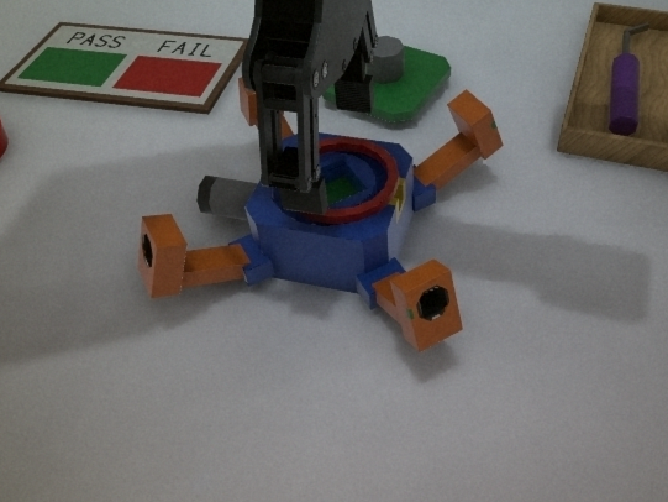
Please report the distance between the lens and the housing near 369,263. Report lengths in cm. 31.1 cm.
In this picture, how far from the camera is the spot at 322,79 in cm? The camera is 24.0 cm from the spot at 322,79.
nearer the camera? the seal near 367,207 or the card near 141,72 It looks like the seal is nearer.
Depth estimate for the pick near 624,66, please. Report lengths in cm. Estimated at 40.0 cm.
